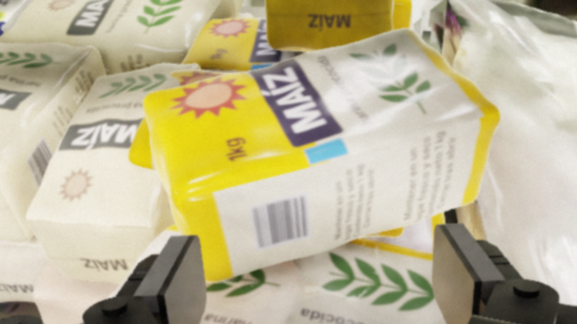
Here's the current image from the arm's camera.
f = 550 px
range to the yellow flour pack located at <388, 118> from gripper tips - 0.13 metres
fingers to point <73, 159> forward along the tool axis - 0.21 metres
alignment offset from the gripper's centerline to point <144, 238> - left 0.10 metres, down 0.06 metres
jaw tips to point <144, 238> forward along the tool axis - 0.16 metres
